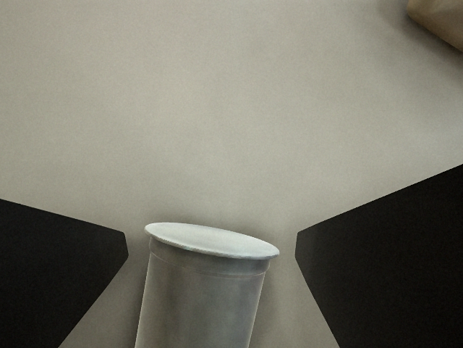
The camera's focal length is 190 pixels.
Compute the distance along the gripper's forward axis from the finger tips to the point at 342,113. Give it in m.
0.074

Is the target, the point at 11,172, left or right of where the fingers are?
left

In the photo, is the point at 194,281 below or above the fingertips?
Below

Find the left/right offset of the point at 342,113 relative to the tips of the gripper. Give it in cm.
right 8.5

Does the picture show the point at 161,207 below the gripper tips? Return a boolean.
False

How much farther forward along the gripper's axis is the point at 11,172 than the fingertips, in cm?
2.8

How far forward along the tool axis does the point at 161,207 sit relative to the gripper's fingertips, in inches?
1.0

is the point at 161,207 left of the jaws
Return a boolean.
True

